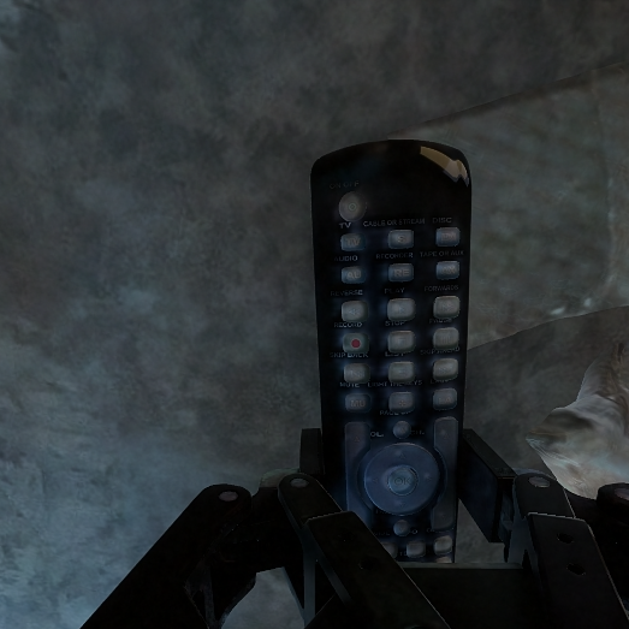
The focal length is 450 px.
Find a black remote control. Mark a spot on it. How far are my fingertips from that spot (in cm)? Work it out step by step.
Where the fingertips would meet: at (384, 451), depth ≈ 16.6 cm
Black remote control: at (383, 445), depth ≈ 14.5 cm
Forward = object depth − fingertip depth = 14.5 − 16.6 = -2.1 cm
Right of the fingertips ≈ -0.5 cm
Down from the fingertips ≈ -0.5 cm
Straight-line distance = √(forward² + right² + down²) = √((-2.1)² + (-0.5)² + (-0.5)²) = 2.2 cm
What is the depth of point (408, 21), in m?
0.151
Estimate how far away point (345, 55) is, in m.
0.155
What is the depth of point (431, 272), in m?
0.133
